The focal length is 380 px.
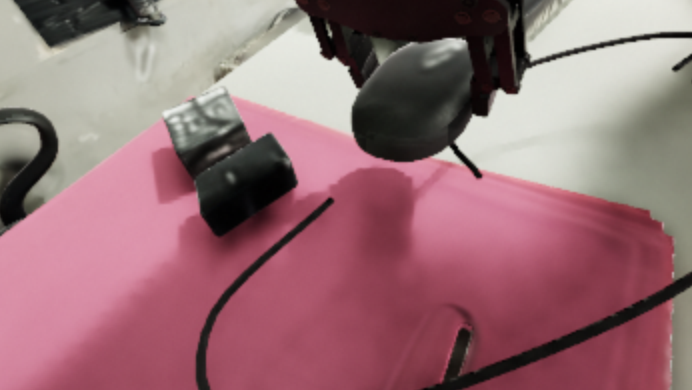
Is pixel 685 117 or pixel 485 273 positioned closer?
pixel 485 273

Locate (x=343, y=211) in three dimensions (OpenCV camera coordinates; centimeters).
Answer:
(-0.1, 1.0, 25.1)

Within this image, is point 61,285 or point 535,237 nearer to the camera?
point 535,237

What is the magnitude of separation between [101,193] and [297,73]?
8.09 inches

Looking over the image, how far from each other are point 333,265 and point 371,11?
0.456ft

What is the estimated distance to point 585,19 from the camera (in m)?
0.38

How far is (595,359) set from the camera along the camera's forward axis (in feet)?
0.57

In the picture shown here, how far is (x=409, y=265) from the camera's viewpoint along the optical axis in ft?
0.72

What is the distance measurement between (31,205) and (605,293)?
1.09m

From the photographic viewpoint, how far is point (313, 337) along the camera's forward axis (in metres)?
0.20

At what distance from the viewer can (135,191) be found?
0.964 feet

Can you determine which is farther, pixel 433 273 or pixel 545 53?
pixel 545 53

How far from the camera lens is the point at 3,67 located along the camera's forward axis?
74.4 cm

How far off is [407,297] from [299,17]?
1.20 meters

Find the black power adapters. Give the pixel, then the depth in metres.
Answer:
(257,171), 0.239 metres

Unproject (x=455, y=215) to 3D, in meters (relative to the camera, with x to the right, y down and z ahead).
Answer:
(0.068, 0.012, 0.235)

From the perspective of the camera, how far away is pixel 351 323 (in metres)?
0.20

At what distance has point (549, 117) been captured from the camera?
29.1cm
